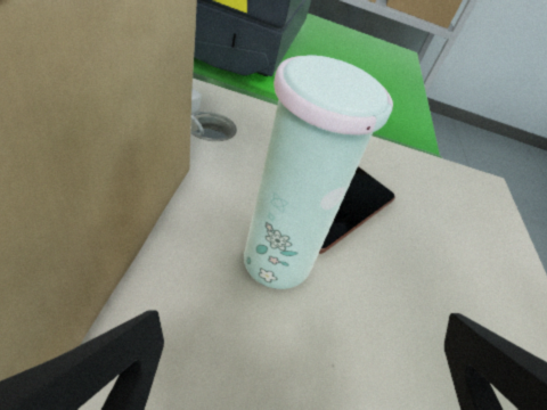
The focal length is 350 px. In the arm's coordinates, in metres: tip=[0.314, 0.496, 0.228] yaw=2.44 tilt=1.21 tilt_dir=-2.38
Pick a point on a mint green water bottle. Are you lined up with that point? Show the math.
Mint green water bottle: pixel (310, 98)
Spot straight below the gripper: below the image
Error right in the image ≈ 0.000 m
Error up in the image ≈ 0.140 m
Image right, in the arm's axes = (cos(yaw), sin(yaw)) = (cos(2.44), sin(2.44)) = (-0.764, 0.645)
Image up, in the arm's axes = (-sin(yaw), cos(yaw)) = (-0.645, -0.764)
Move = error right * image right + error up * image up = 0.000 * (-0.764, 0.645) + 0.140 * (-0.645, -0.764) = (-0.090, -0.107) m
Goal = tip + move = (0.314, 0.496) + (-0.090, -0.107) = (0.224, 0.389) m
Distance to move = sqrt((-0.090)^2 + (-0.107)^2) = 0.140 m
Lined up (within 0.02 m)? 0.140 >= 0.02, so no
